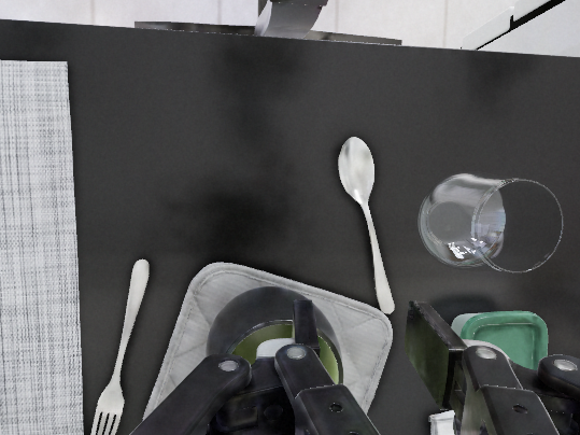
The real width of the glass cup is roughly 3.0 in.
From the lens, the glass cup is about 16.2 in away.
